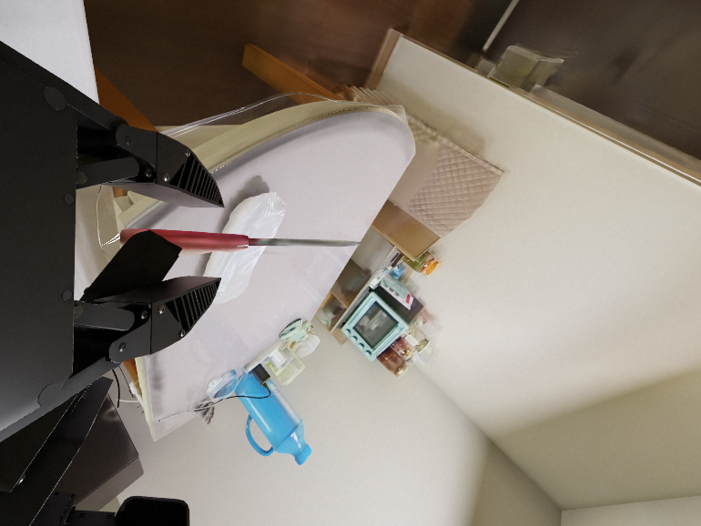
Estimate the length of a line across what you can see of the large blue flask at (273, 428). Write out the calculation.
Actual size ≈ 20.0 cm
Edge pixels: (249, 442), (298, 414)
Size in the image = √((298 - 249)² + (442 - 414)²) = 56 px
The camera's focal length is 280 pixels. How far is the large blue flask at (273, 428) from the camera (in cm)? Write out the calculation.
Depth = focal length · actual size / size in the image = 280 · 20.0 / 56 = 100.0 cm
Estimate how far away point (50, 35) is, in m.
0.226
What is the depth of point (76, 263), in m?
0.374
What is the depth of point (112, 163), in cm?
9.6
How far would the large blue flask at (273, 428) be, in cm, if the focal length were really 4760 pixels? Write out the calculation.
Depth = focal length · actual size / size in the image = 4760 · 20.0 / 56 = 1700.0 cm
